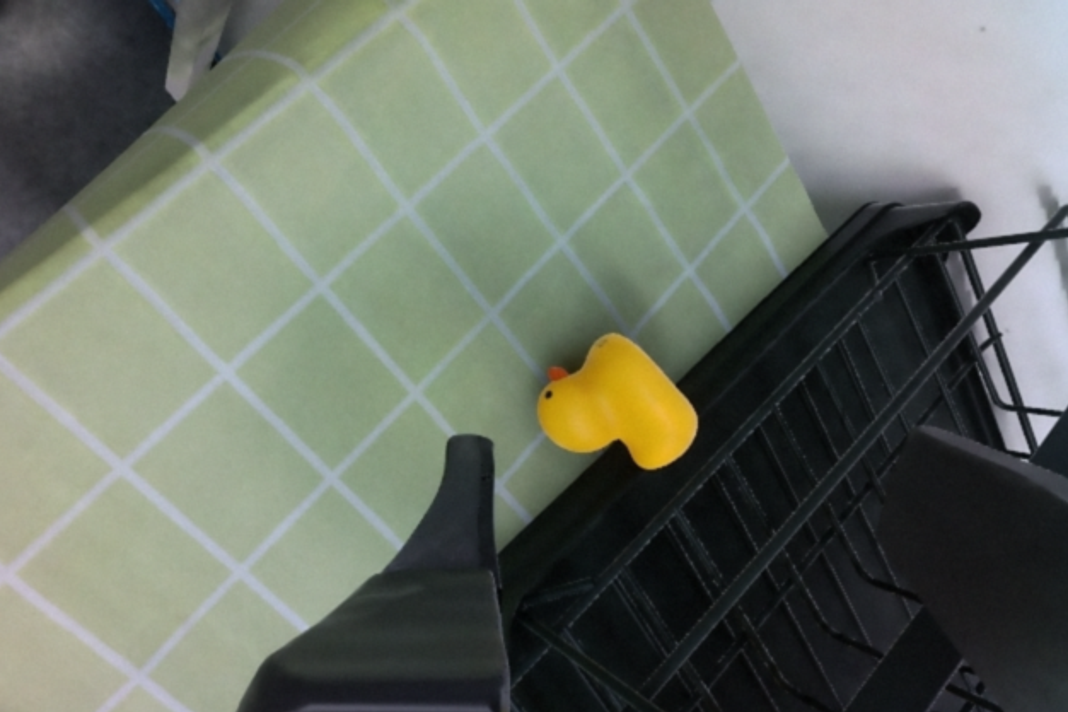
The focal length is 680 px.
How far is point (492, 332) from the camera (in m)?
0.241
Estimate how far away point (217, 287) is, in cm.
20.1
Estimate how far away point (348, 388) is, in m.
0.220
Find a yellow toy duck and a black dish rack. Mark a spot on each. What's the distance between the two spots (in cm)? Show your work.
Yellow toy duck: at (603, 417), depth: about 22.8 cm
Black dish rack: at (927, 666), depth: about 14.8 cm
Difference in the image plane: about 7.0 cm
Depth difference = 22.8 - 14.8 = 8.0 cm
Total distance = sqrt(difference in the image plane^2 + depth difference^2) = sqrt(7.0^2 + 8.0^2) = 10.6 cm
